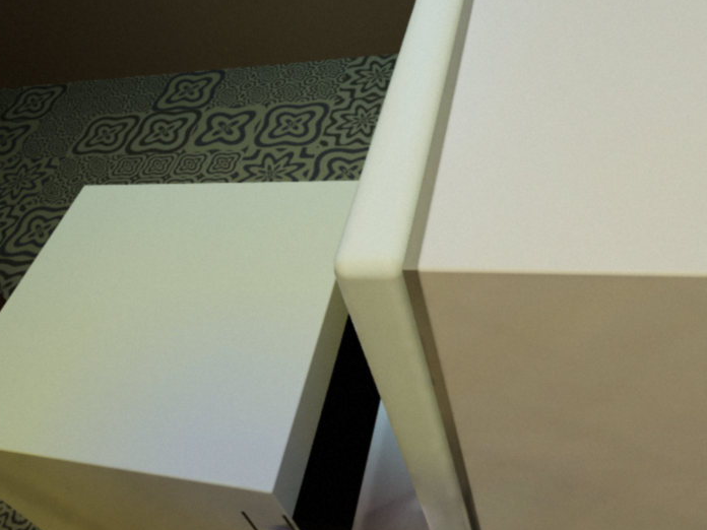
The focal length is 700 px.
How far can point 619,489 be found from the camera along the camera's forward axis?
0.56m

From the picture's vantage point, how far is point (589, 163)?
43.2 cm

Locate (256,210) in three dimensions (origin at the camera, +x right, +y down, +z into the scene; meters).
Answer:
(-0.168, -0.094, 1.198)

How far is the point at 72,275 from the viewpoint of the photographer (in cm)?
118.9

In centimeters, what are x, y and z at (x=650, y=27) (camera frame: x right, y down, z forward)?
(21.3, -17.1, 51.3)

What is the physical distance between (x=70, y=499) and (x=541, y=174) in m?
0.94

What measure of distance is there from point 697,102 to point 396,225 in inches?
8.00

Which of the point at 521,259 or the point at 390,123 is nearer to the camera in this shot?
the point at 521,259

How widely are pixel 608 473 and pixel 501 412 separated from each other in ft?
0.34

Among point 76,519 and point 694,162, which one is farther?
point 76,519

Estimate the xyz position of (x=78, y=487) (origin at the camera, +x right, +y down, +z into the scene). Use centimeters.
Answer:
(-40.5, 32.8, 101.4)

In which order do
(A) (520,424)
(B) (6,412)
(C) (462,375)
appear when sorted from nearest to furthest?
1. (C) (462,375)
2. (A) (520,424)
3. (B) (6,412)

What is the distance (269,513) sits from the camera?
2.935 feet

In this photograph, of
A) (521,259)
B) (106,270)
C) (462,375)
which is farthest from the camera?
(106,270)

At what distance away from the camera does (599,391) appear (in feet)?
1.51

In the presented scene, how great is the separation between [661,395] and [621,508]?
176 mm

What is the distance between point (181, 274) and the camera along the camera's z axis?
1131mm

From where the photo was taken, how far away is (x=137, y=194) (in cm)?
130.7

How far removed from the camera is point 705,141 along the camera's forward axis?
423mm

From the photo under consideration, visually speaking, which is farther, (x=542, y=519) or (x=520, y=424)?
(x=542, y=519)

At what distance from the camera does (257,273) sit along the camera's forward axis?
3.590 ft

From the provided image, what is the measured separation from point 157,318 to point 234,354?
6.42 inches

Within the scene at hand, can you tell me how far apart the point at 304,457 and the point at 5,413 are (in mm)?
456
